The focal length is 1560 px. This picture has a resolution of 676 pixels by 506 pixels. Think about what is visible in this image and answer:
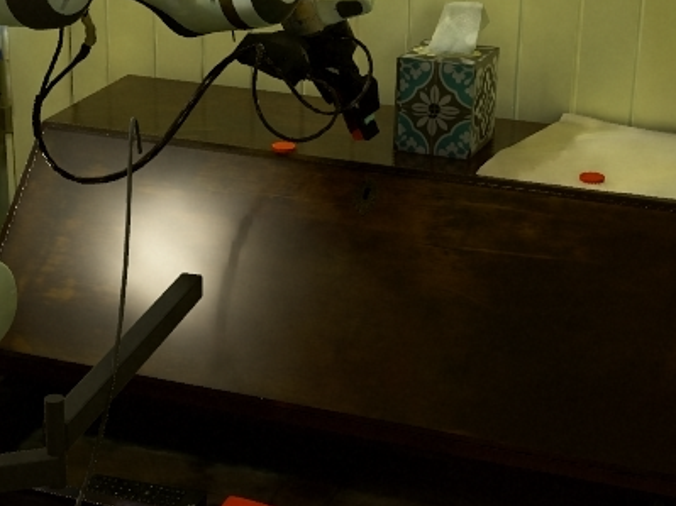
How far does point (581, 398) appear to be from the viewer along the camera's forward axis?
6.095 ft

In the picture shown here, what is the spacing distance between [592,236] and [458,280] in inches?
6.88

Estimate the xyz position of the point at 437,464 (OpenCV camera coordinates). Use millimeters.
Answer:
(132, 280, 2066)

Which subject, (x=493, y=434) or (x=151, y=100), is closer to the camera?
(x=493, y=434)

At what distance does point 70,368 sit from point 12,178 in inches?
25.87

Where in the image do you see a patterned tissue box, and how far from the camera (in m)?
(431, 122), 2.084 m

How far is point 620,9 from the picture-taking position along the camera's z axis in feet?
7.136

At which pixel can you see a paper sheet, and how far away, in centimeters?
(649, 163), 207.8 centimeters

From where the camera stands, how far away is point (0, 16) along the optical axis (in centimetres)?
150.2

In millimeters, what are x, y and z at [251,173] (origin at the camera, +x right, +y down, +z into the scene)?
(-116, -107, 2093)

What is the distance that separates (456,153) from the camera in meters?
2.088

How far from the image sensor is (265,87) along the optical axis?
7.895 feet

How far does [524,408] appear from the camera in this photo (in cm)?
186.9

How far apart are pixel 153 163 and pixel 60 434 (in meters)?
1.062

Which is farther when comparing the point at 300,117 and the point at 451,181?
the point at 300,117

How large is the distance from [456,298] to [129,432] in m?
0.511

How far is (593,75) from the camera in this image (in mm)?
2221

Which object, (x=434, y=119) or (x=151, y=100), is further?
(x=151, y=100)

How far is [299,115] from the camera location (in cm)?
226.2
